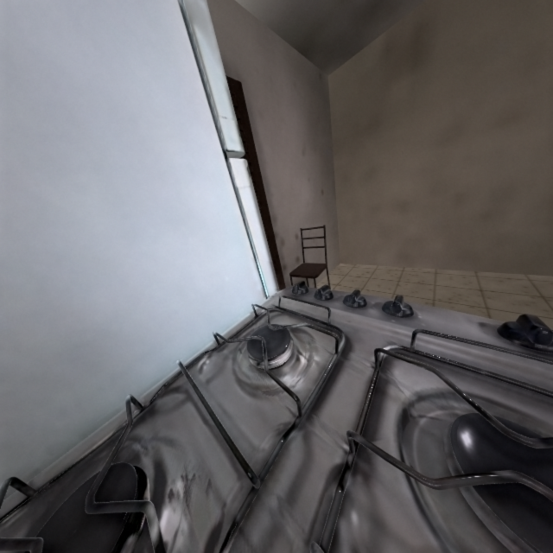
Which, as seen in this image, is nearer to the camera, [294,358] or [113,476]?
[113,476]

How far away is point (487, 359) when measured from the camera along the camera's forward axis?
198 millimetres

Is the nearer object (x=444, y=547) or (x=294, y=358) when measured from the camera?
(x=444, y=547)

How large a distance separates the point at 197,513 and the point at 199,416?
0.262 feet

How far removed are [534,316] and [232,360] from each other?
435 mm

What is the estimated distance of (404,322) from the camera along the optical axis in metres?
0.273

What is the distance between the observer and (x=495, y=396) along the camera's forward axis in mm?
167

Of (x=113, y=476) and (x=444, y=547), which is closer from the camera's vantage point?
(x=444, y=547)

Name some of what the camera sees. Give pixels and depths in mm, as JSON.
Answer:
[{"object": "stove grate", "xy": [123, 506], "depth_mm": 121}, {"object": "stove knob", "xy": [528, 325], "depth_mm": 204}]

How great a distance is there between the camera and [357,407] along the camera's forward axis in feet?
0.598

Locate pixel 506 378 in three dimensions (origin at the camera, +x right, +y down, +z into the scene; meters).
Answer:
(0.243, 0.108, 0.169)

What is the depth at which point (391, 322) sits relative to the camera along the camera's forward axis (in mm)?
277

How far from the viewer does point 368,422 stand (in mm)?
168

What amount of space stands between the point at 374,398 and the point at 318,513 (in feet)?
0.362

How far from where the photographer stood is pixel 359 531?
11.6 cm

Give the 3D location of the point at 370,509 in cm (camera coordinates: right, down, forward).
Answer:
(7.2, 17.9, 12.3)

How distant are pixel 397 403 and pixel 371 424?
0.039 meters

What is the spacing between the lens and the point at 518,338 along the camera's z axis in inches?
8.10
